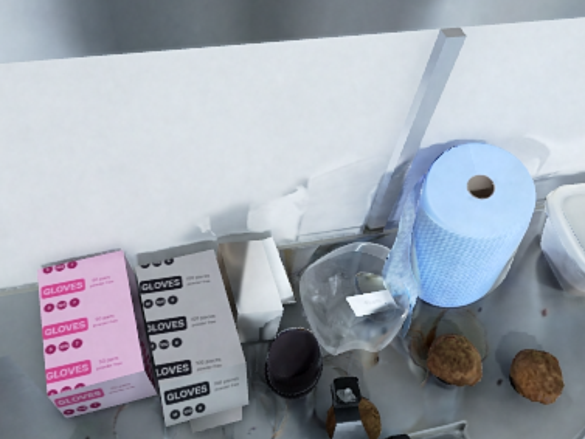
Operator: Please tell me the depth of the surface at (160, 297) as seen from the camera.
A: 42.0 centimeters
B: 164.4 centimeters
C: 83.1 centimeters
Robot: C
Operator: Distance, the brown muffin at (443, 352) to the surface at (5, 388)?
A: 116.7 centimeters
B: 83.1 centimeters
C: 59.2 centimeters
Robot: C
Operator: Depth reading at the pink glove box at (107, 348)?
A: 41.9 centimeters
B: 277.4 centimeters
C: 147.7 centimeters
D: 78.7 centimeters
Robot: D
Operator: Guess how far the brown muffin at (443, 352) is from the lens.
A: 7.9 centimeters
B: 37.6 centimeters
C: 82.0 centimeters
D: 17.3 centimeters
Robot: C
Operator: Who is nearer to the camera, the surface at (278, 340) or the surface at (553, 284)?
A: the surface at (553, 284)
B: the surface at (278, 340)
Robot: B
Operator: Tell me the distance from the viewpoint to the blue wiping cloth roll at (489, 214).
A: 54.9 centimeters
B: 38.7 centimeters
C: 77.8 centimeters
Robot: C
